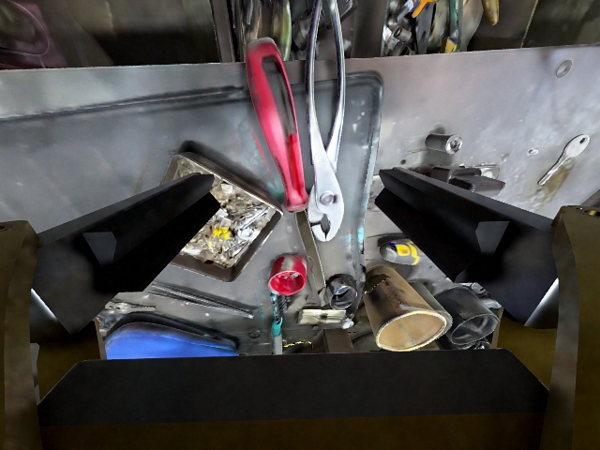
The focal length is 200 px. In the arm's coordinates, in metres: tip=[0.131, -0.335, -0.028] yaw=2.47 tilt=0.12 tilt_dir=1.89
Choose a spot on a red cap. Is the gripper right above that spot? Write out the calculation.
Red cap: at (288, 285)
Going straight down, the gripper lands at: (292, 168)
Offset right in the image ~ -0.010 m
Offset up in the image ~ -0.140 m
Image right, in the arm's axes = (cos(yaw), sin(yaw)) = (cos(2.47), sin(2.47)) = (-0.783, 0.622)
Image up, in the arm's axes = (-sin(yaw), cos(yaw)) = (-0.622, -0.783)
Move = offset right * image right + offset up * image up = -0.010 * (-0.783, 0.622) + (-0.140) * (-0.622, -0.783) = (0.095, 0.103) m
New position = tip + move = (0.131, -0.335) + (0.095, 0.103) = (0.226, -0.232) m
Distance to move = sqrt(0.095**2 + 0.103**2) = 0.140 m
Lined up (within 0.02 m)? 0.140 >= 0.02, so no
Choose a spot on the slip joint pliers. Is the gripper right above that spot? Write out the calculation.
Slip joint pliers: at (322, 158)
Going straight down, the gripper lands at: (292, 168)
Offset right in the image ~ 0.027 m
Offset up in the image ~ 0.003 m
Image right, in the arm's axes = (cos(yaw), sin(yaw)) = (cos(2.47), sin(2.47)) = (-0.783, 0.622)
Image up, in the arm's axes = (-sin(yaw), cos(yaw)) = (-0.622, -0.783)
Move = offset right * image right + offset up * image up = 0.027 * (-0.783, 0.622) + 0.003 * (-0.622, -0.783) = (-0.023, 0.014) m
New position = tip + move = (0.131, -0.335) + (-0.023, 0.014) = (0.108, -0.321) m
Distance to move = sqrt((-0.023)**2 + 0.014**2) = 0.027 m
Lined up (within 0.02 m)? 0.027 >= 0.02, so no
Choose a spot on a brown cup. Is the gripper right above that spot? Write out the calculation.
Brown cup: at (405, 321)
Going straight down, the gripper lands at: (292, 168)
Offset right in the image ~ 0.132 m
Offset up in the image ~ -0.192 m
Image right, in the arm's axes = (cos(yaw), sin(yaw)) = (cos(2.47), sin(2.47)) = (-0.783, 0.622)
Image up, in the arm's axes = (-sin(yaw), cos(yaw)) = (-0.622, -0.783)
Move = offset right * image right + offset up * image up = 0.132 * (-0.783, 0.622) + (-0.192) * (-0.622, -0.783) = (0.016, 0.232) m
New position = tip + move = (0.131, -0.335) + (0.016, 0.232) = (0.147, -0.103) m
Distance to move = sqrt(0.016**2 + 0.232**2) = 0.233 m
Lined up (within 0.02 m)? 0.233 >= 0.02, so no
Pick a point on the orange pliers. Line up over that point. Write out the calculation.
Orange pliers: at (425, 23)
Going straight down, the gripper lands at: (292, 168)
Offset right in the image ~ 0.156 m
Offset up in the image ~ 0.117 m
Image right, in the arm's axes = (cos(yaw), sin(yaw)) = (cos(2.47), sin(2.47)) = (-0.783, 0.622)
Image up, in the arm's axes = (-sin(yaw), cos(yaw)) = (-0.622, -0.783)
Move = offset right * image right + offset up * image up = 0.156 * (-0.783, 0.622) + 0.117 * (-0.622, -0.783) = (-0.195, 0.005) m
New position = tip + move = (0.131, -0.335) + (-0.195, 0.005) = (-0.064, -0.330) m
Distance to move = sqrt((-0.195)**2 + 0.005**2) = 0.195 m
Lined up already (within 0.02 m)? 0.195 >= 0.02, so no
